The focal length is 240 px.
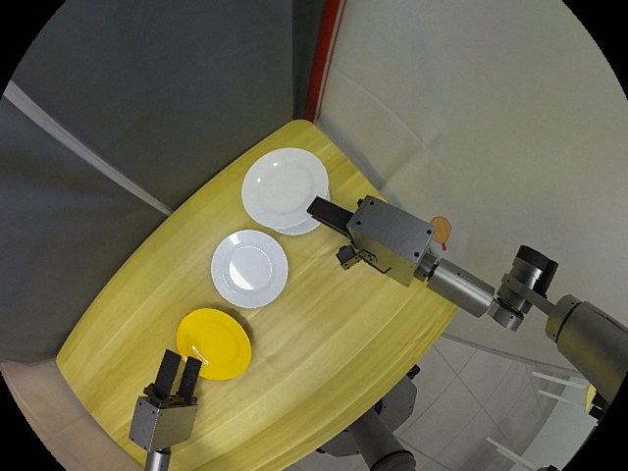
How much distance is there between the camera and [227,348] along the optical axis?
0.38m

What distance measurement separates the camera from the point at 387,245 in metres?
0.22

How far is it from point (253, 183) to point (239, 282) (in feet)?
0.60

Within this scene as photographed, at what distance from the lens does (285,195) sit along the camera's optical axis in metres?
0.37

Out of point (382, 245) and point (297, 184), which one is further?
point (297, 184)

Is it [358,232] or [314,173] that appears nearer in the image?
[358,232]

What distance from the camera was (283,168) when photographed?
38.5 centimetres

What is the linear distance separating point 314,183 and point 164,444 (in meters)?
0.50

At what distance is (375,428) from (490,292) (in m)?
0.70

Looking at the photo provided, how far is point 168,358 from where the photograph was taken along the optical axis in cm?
28.6

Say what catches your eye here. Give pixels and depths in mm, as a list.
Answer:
- yellow plate [201,328]: 378 mm
- white plate [280,190]: 375 mm

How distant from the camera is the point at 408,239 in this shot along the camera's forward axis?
0.712 ft

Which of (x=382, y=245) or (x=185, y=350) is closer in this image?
(x=382, y=245)

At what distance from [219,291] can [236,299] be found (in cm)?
3.6

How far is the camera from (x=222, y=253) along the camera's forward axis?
0.41m

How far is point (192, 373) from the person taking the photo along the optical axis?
0.34 m

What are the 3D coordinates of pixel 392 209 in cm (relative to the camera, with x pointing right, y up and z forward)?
(8.2, 2.7, 23.4)

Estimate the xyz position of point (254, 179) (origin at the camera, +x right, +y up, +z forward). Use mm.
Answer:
(-100, 95, 382)
